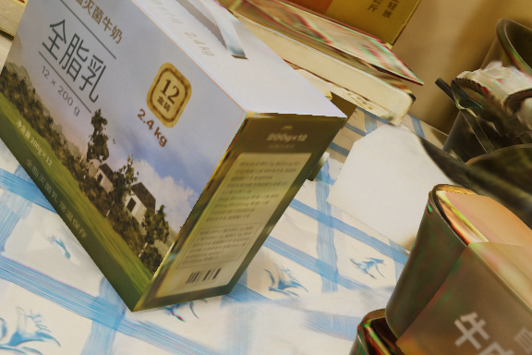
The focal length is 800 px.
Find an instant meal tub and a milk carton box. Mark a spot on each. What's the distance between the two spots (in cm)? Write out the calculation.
Instant meal tub: pixel (471, 328), depth ≈ 43.0 cm
Milk carton box: pixel (125, 69), depth ≈ 64.6 cm
Difference across the image ≈ 28.1 cm
Depth difference = 64.6 − 43.0 = 21.6 cm
Straight-line distance = √(difference across the image² + depth difference²) = √(28.1² + 21.6²) = 35.4 cm
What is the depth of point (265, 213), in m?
0.686
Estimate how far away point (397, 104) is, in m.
1.052
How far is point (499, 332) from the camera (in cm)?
41.6
